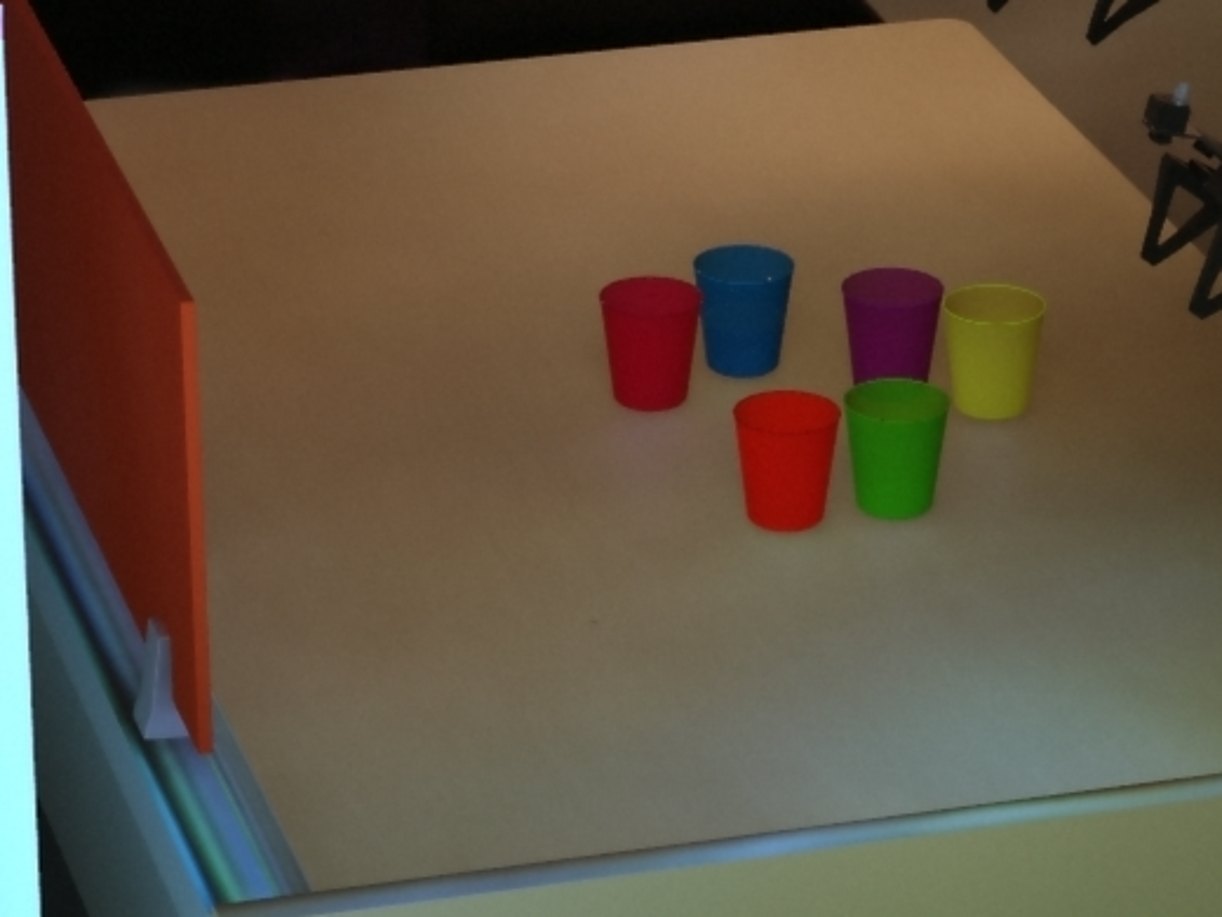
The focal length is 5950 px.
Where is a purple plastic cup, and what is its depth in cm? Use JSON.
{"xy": [891, 309], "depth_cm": 437.4}
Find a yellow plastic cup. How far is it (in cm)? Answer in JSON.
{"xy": [1004, 367], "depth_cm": 437.0}
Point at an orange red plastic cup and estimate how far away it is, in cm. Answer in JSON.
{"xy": [797, 490], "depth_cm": 418.8}
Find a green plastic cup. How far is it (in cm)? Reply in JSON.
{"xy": [894, 457], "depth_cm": 420.1}
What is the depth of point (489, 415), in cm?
438.5
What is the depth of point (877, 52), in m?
5.10
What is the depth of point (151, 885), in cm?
376.5
